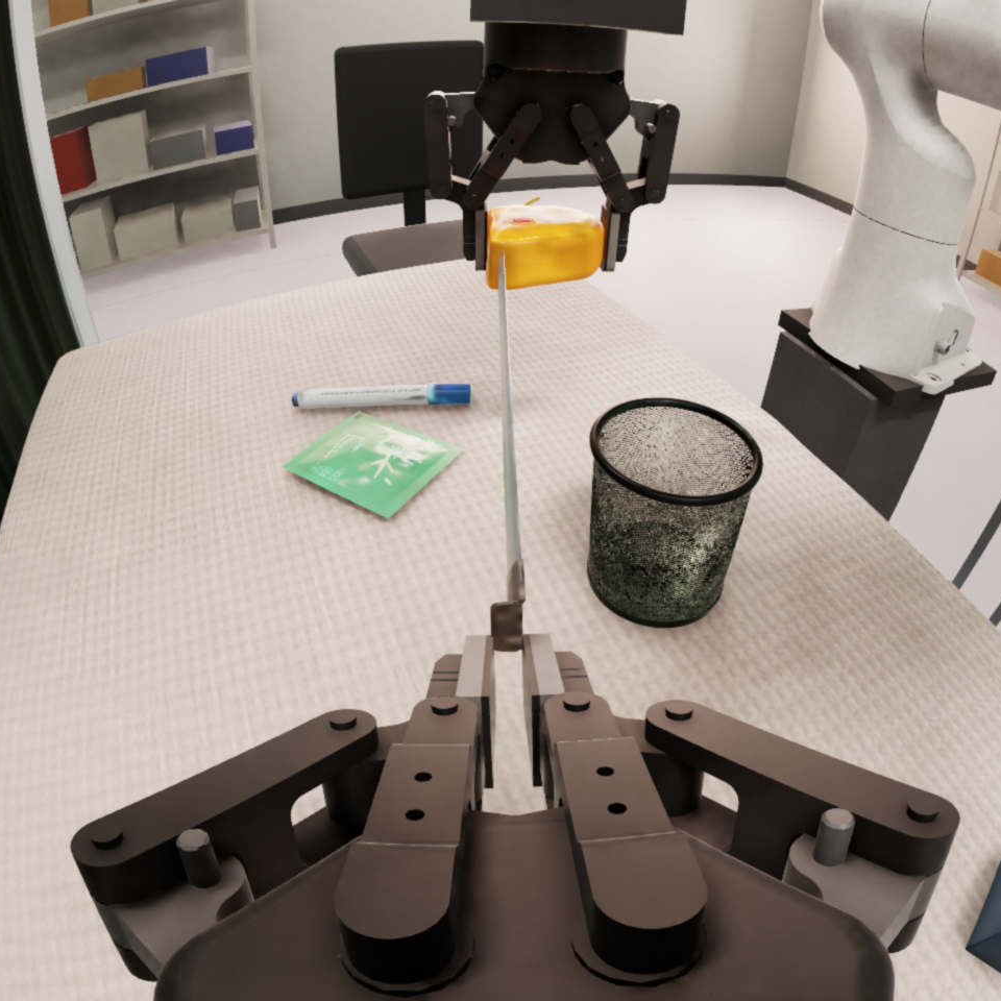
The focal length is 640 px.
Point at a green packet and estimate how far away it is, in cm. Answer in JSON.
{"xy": [387, 464], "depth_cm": 42.1}
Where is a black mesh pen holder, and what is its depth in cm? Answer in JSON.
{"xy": [606, 589], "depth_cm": 35.2}
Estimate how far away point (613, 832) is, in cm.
7.0
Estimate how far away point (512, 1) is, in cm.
20.6
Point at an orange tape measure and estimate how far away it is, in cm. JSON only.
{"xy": [550, 243], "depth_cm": 32.2}
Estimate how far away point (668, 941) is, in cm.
5.2
